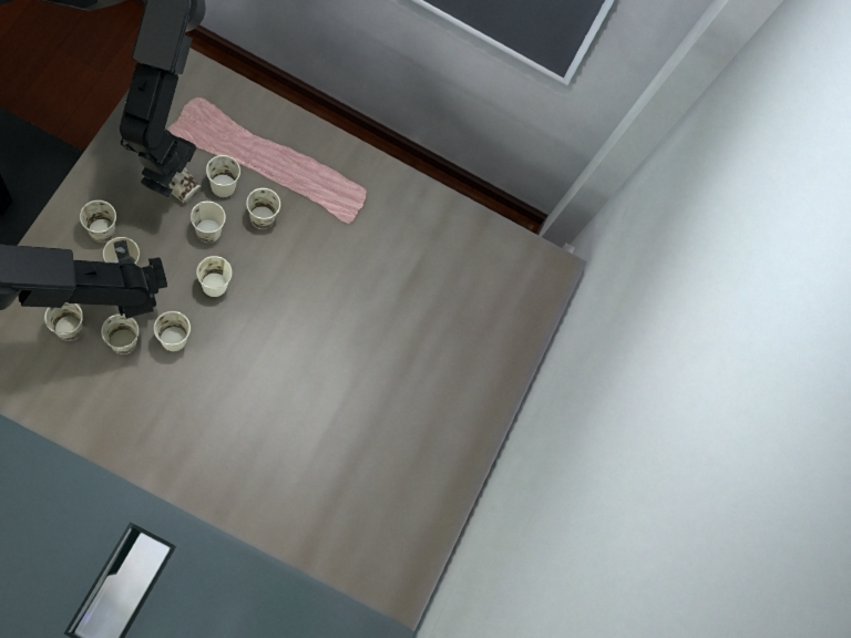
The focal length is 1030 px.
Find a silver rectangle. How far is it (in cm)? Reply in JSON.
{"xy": [133, 570], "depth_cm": 216.5}
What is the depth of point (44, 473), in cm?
219.0
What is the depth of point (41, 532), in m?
2.154
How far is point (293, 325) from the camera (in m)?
2.392
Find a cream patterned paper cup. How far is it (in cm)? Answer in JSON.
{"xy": [96, 227], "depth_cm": 236.8}
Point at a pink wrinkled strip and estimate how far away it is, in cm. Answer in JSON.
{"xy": [323, 178], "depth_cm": 250.7}
